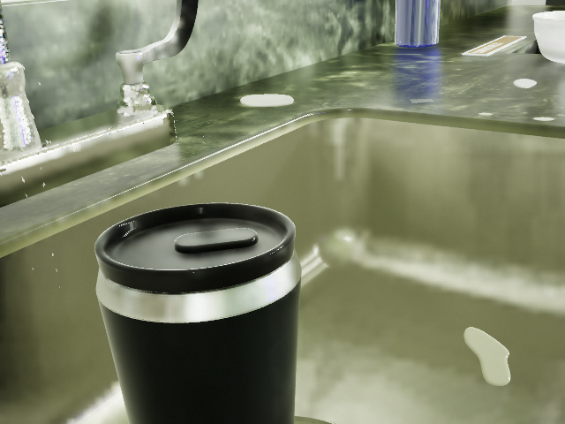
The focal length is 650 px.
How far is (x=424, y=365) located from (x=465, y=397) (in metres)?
0.040

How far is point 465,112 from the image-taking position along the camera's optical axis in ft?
1.698

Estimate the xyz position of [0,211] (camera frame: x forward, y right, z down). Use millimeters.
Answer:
(350, -152, 0)

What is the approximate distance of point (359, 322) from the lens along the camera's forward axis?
0.500m

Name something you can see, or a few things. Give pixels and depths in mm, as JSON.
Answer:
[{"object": "faucet handle", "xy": [187, 10], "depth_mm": 506}]

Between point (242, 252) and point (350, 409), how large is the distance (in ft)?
0.637

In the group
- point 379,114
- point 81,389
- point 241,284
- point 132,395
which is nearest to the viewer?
point 241,284

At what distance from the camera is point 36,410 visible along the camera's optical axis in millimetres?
349

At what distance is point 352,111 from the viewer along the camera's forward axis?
54.9 centimetres

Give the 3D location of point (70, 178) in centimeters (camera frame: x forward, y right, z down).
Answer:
(39.2, -12.8, -2.0)

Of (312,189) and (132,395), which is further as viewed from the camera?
(312,189)

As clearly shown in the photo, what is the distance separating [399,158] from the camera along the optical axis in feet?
1.782

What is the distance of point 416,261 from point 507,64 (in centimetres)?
29.0

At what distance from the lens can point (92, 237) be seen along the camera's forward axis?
1.202ft

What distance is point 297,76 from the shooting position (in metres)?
0.700

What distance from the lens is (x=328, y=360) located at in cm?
46.0

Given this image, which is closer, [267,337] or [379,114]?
[267,337]

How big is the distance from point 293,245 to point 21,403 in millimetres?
181
